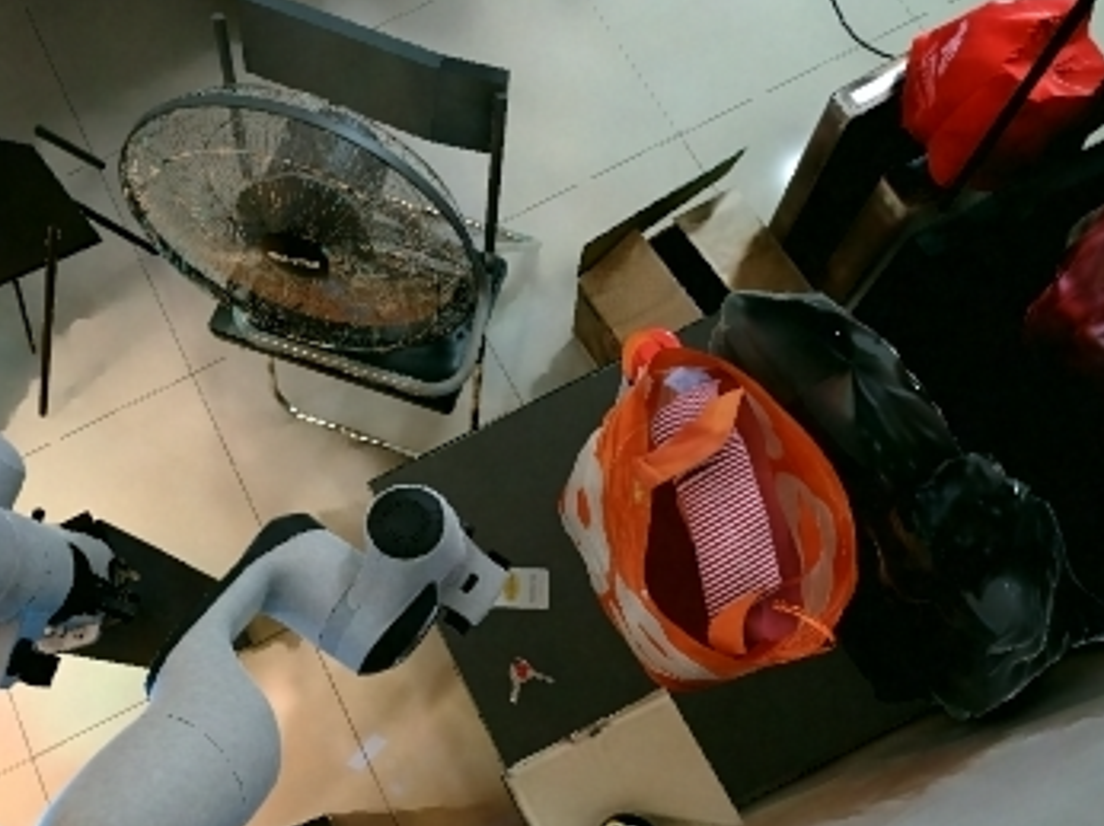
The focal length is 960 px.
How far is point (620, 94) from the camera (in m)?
2.17
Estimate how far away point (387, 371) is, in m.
1.54
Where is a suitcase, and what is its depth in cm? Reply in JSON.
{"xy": [856, 218], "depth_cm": 162.8}
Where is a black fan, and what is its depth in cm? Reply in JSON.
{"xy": [276, 167], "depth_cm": 118.4}
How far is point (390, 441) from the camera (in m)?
2.01
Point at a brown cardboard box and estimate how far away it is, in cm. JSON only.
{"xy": [633, 779], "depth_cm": 81.9}
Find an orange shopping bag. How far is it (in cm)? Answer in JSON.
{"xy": [805, 524], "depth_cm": 95.6}
